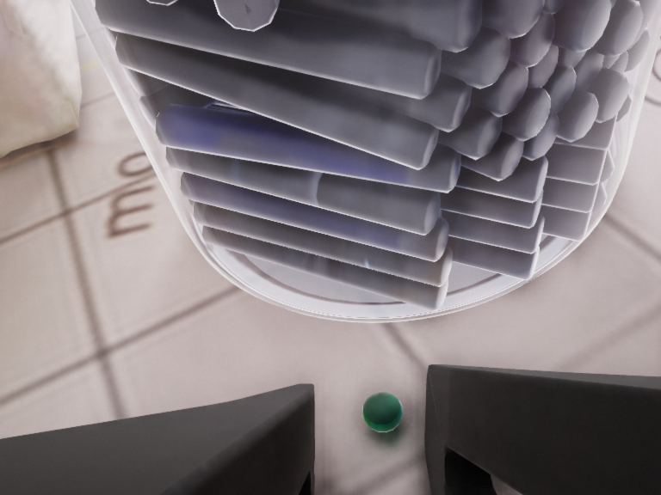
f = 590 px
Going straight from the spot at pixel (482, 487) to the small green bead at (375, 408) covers 2.2 centimeters.
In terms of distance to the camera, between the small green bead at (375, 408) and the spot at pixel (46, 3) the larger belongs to the spot at pixel (46, 3).
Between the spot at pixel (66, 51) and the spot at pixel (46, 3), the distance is 1.7 centimeters.
